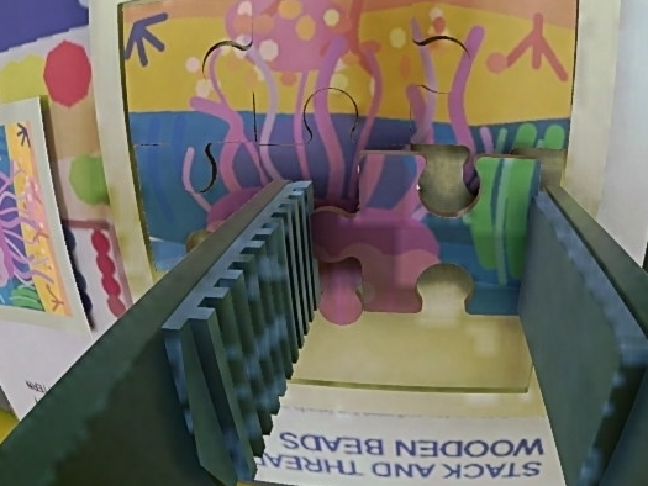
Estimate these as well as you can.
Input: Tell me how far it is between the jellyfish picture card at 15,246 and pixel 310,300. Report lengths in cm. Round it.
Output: About 10 centimeters
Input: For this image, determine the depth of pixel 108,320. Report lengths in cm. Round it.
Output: About 13 centimeters
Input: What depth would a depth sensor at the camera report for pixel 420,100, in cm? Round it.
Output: About 8 centimeters
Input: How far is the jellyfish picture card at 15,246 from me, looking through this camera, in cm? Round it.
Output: About 12 centimeters
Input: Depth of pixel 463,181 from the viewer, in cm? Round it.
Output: About 9 centimeters
